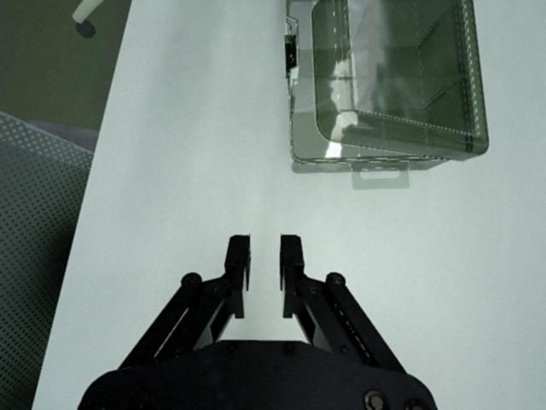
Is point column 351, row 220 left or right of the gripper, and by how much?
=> 0.063 metres to the right
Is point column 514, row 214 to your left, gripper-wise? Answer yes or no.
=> No
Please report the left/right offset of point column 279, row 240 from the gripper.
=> 0.008 metres to the right
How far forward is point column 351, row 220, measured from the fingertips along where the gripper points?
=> 0.072 metres
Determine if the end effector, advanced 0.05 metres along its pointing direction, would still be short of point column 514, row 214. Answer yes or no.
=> Yes
